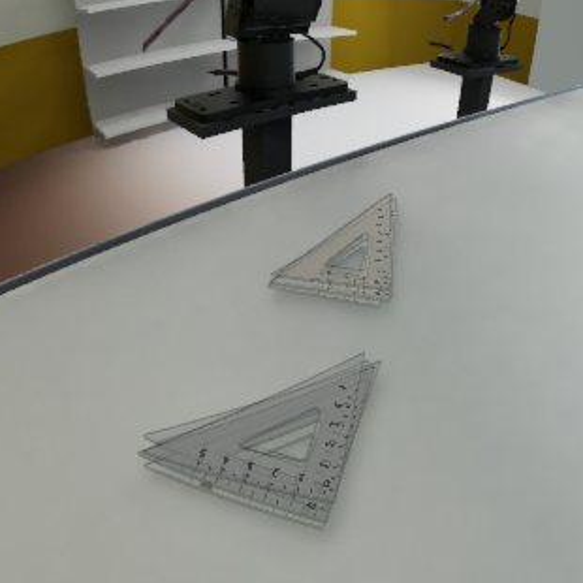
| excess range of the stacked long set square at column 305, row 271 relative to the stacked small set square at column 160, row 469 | 3.5 inches |
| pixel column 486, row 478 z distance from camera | 6.9 inches |
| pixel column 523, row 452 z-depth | 7.2 inches |
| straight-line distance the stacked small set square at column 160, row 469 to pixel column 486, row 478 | 5.3 inches |
